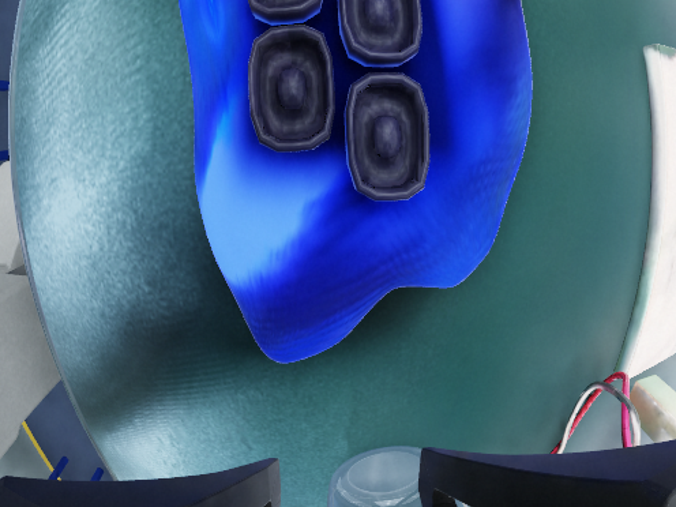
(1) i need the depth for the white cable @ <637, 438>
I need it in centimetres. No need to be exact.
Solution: 11 cm
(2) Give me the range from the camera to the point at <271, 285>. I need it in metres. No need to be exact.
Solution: 0.14 m
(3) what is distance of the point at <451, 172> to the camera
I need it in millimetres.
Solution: 139 mm
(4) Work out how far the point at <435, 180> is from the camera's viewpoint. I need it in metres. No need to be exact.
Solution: 0.14 m
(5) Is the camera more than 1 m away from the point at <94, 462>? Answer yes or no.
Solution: Yes
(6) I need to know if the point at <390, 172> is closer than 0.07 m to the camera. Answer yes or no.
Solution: No
